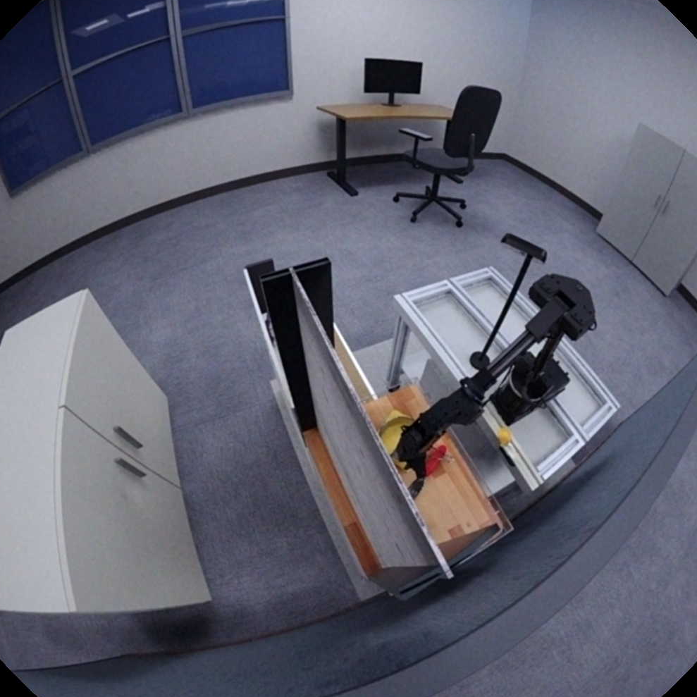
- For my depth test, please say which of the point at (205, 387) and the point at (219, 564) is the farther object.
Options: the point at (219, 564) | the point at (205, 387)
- the point at (205, 387)
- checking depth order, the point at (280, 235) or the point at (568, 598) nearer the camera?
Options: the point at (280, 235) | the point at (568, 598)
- the point at (568, 598)
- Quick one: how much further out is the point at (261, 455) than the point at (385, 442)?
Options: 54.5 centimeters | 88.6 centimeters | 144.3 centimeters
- 54.5 centimeters
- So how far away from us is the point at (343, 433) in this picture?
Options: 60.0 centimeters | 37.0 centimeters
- 37.0 centimeters
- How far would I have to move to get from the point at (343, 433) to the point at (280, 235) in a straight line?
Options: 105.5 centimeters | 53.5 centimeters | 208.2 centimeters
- 208.2 centimeters
